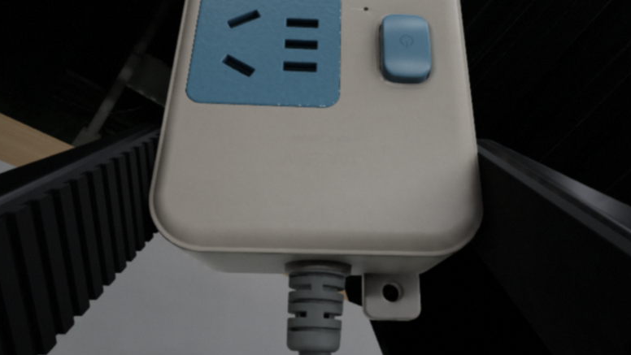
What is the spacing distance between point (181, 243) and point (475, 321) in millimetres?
1575

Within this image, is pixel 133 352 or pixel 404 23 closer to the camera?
pixel 404 23

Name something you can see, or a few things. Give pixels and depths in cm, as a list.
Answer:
- white power strip (250, 171): 8.6 cm

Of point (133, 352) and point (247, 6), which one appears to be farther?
point (133, 352)

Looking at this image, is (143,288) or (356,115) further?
(143,288)

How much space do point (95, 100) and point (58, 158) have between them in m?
1.98

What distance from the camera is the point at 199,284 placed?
0.37 m

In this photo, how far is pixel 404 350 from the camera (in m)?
1.66

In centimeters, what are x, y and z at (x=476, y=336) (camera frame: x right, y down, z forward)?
(57.4, 56.8, 142.9)

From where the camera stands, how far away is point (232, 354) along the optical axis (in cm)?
32.9

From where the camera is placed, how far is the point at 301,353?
84mm

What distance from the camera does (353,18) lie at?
0.10 metres

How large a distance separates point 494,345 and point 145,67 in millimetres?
1544

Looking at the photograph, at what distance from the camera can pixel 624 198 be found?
1.23 m

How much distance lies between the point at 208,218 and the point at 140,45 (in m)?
1.52

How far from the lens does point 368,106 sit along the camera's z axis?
0.302 ft

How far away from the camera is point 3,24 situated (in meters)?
1.44

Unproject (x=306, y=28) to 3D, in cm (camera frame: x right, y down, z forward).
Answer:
(-0.2, -3.5, 10.0)
